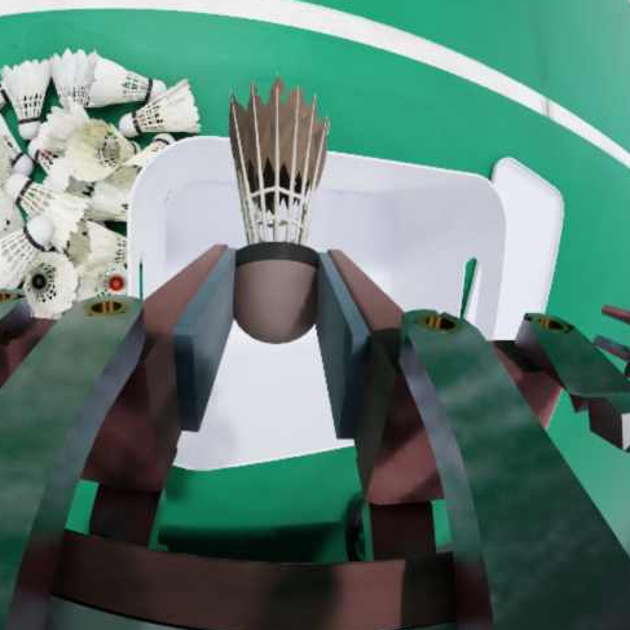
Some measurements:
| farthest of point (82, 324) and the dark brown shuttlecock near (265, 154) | The dark brown shuttlecock near (265, 154) |
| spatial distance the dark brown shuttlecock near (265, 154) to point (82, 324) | 8.4 cm |
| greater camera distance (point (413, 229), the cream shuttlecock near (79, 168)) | Point (413, 229) |
